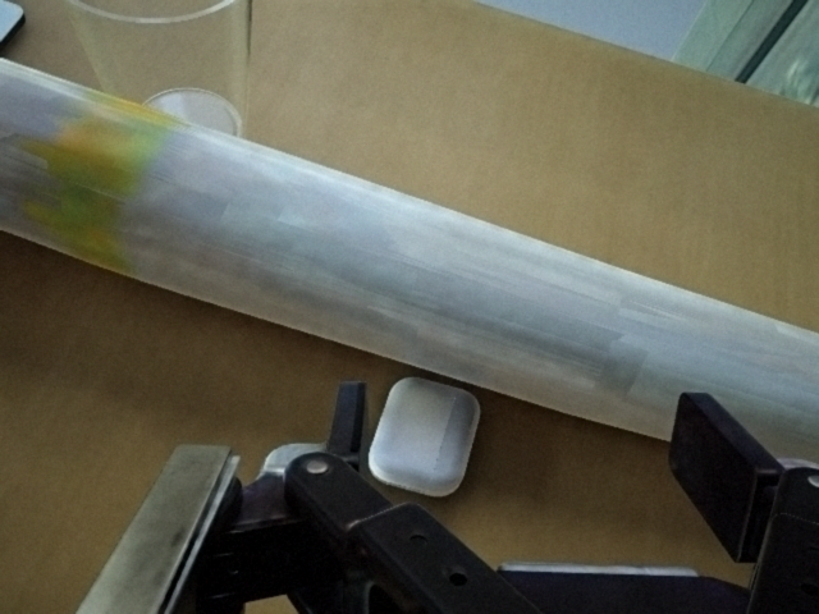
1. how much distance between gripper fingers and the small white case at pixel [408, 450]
12.4 cm
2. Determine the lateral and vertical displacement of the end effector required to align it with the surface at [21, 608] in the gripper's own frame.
18.0 cm left / 11.6 cm down
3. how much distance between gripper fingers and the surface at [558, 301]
11.8 cm
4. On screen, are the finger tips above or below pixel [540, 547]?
above
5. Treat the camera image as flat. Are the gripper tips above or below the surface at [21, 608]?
above
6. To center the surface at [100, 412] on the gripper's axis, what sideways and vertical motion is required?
16.7 cm left / 6.0 cm down
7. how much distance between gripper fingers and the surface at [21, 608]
22.1 cm
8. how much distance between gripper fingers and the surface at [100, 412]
21.1 cm
